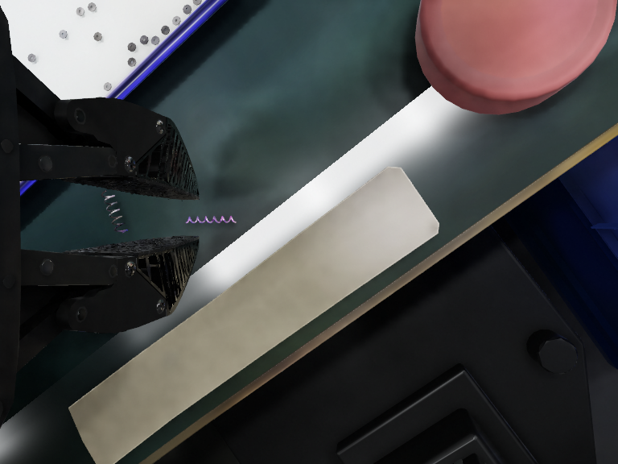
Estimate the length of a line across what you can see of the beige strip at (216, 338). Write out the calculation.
Real span ~ 23.4 cm
Opposite edges: (80, 436), (419, 194)
Span in the image = sqrt((419 - 80)**2 + (436 - 194)**2) = 417 px
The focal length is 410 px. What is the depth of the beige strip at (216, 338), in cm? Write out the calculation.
Distance from the camera = focal length * real span / span in the image = 410 * 23.4 / 417 = 23.0 cm
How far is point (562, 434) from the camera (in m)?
0.621
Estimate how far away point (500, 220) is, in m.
0.905
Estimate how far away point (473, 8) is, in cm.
17.5
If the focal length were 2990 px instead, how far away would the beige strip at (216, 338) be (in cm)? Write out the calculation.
Distance from the camera = focal length * real span / span in the image = 2990 * 23.4 / 417 = 167.8 cm
